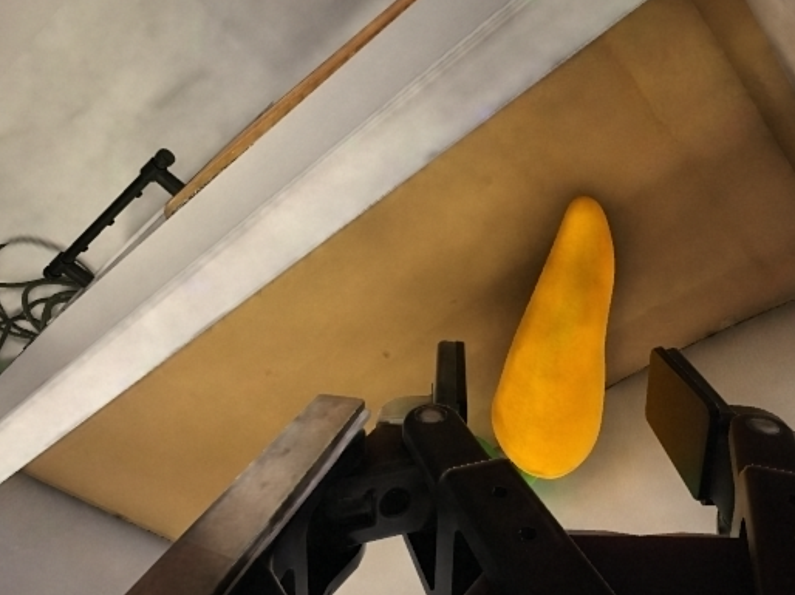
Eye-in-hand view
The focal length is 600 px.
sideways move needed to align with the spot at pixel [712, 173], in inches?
Right: 2.0 in
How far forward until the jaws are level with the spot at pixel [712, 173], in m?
0.027 m
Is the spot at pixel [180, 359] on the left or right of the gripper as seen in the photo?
Left
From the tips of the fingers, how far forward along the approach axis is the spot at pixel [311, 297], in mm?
41 mm
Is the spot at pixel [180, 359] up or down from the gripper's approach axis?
Down
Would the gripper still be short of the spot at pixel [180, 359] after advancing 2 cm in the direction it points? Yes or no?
Yes
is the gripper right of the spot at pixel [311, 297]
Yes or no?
Yes
